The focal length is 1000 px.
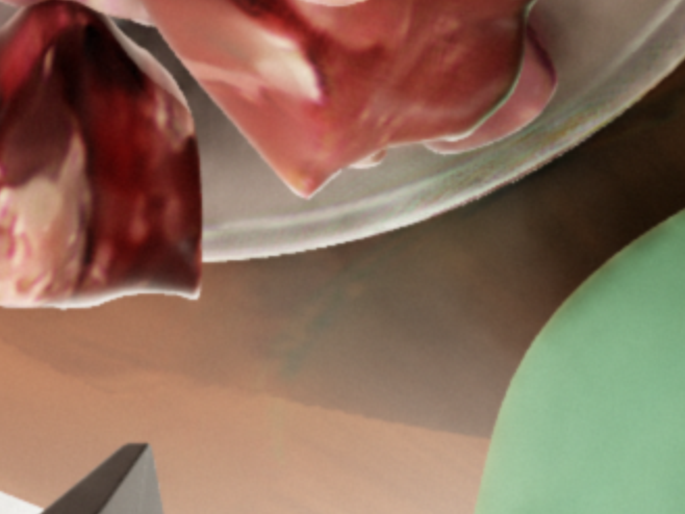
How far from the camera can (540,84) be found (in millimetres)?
209

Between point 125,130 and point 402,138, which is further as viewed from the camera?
point 125,130

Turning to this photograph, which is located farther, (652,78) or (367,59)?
(652,78)

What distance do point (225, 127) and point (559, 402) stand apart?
0.330 feet

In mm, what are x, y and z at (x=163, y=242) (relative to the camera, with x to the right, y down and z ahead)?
(-36, -3, 206)

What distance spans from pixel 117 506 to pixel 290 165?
2.78 inches

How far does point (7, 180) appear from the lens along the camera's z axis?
18.6 cm

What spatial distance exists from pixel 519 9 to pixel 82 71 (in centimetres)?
8.7

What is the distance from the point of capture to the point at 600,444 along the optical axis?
7.51 inches

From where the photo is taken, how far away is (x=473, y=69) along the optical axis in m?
0.155

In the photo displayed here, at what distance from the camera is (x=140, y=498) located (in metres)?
0.113

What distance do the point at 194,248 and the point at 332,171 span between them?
0.060m

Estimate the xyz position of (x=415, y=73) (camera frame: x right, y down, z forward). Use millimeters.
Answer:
(11, -28, 151)

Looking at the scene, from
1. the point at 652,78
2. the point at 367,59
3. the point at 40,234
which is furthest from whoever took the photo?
the point at 652,78

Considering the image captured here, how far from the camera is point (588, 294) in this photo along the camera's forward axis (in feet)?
0.766

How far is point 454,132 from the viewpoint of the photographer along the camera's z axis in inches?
6.30

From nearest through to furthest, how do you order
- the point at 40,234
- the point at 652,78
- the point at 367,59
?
the point at 367,59 < the point at 40,234 < the point at 652,78

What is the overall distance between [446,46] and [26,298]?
0.325ft

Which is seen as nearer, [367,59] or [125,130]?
[367,59]

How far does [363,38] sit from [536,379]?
11.9 cm

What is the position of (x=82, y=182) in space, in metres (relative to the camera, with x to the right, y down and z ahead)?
(-0.051, -0.015, 0.198)

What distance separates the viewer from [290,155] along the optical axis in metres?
0.159

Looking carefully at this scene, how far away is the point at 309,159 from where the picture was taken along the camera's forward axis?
15.7cm
